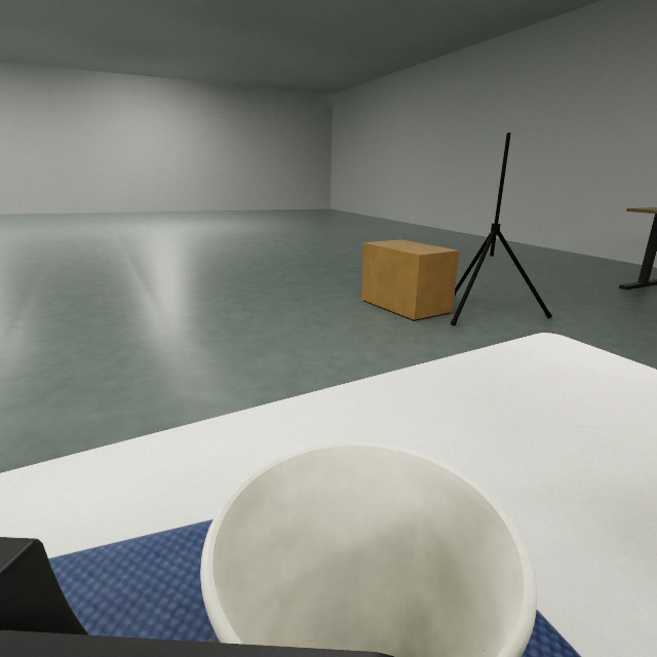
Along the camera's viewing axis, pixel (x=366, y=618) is 16.0 centimetres out.
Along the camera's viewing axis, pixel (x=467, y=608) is 12.8 centimetres out.
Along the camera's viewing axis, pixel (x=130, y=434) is 172.6 centimetres out.
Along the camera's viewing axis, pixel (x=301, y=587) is 15.0 centimetres out.
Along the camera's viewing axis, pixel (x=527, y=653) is 19.3 centimetres out.
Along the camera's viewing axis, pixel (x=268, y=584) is 13.8 centimetres out.
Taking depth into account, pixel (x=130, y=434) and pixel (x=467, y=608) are 182.3 centimetres apart.
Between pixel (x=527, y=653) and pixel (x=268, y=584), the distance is 13.5 centimetres.
